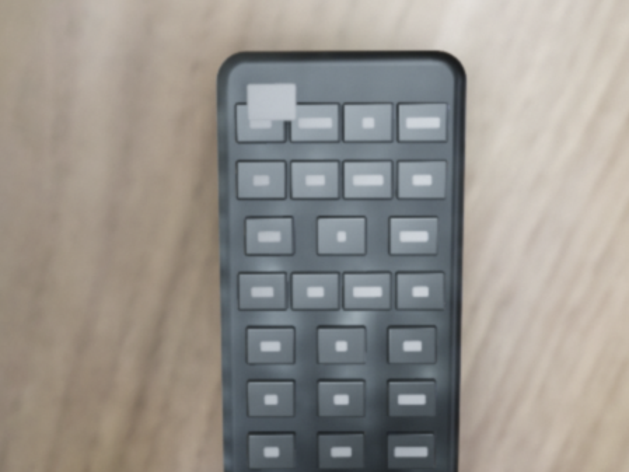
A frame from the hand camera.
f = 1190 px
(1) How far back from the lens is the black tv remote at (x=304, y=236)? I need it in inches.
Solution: Looks like 7.8 inches.
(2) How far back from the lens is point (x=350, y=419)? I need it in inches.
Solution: Looks like 7.9 inches.
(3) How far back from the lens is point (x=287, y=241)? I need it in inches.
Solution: Looks like 7.7 inches.
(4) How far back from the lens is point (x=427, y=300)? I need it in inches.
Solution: Looks like 7.8 inches.
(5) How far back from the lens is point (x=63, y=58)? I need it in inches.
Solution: Looks like 8.3 inches.
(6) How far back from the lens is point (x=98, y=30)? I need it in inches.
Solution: Looks like 8.3 inches.
